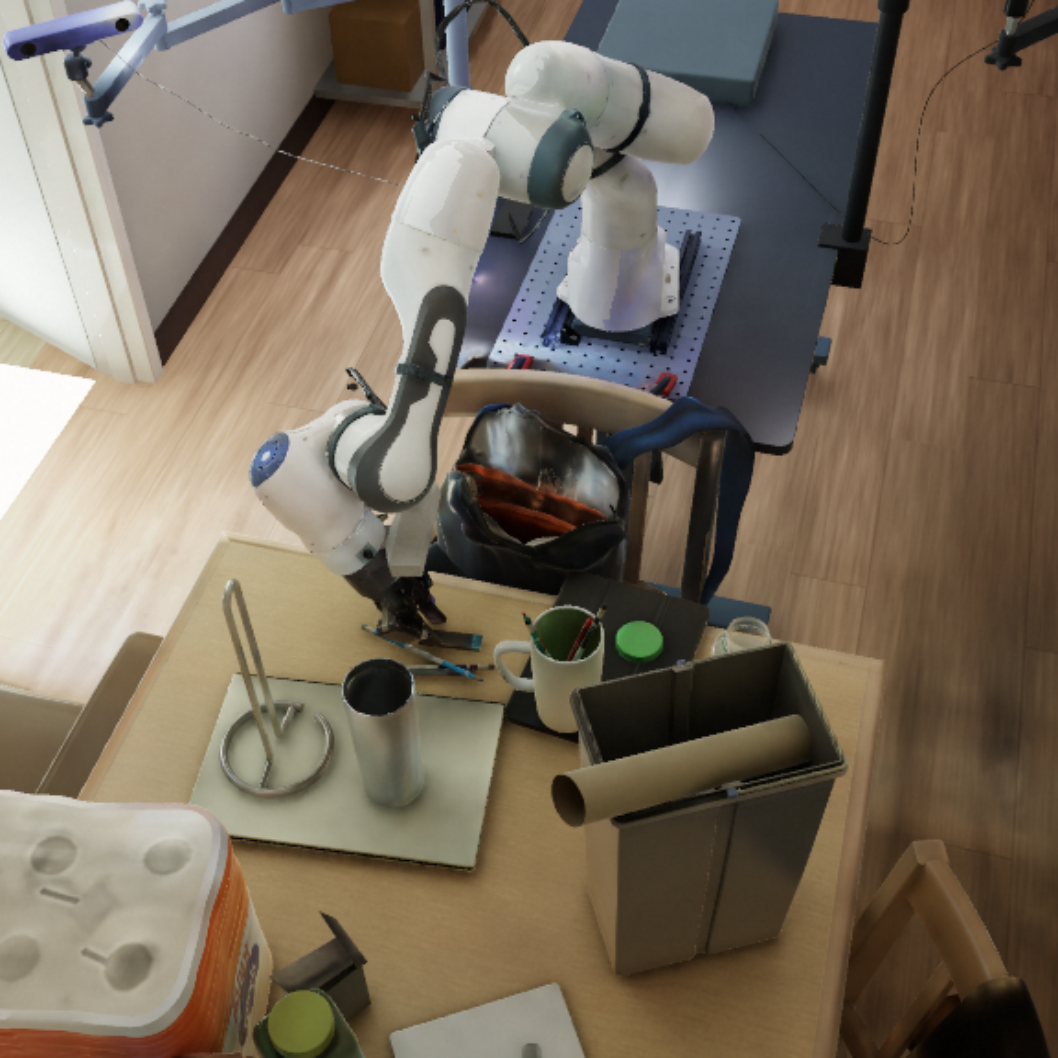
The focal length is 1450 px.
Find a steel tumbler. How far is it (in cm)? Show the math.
Pixel: (371, 691)
Edges: (351, 737), (418, 728)
Apparent size = sqrt((418 - 351)^2 + (737 - 728)^2) = 68 px
Real size ≈ 7.5 cm
Depth = focal length * real size / apparent size = 1450 * 7.5 / 68 = 159.9 cm
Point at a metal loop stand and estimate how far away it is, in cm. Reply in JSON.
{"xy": [280, 731], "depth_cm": 174.5}
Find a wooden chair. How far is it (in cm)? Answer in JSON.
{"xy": [921, 871], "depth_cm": 153.4}
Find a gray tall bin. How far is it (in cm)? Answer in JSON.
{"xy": [687, 904], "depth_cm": 145.9}
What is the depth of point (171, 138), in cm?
327.6
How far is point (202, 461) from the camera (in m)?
3.218
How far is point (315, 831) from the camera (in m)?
1.677
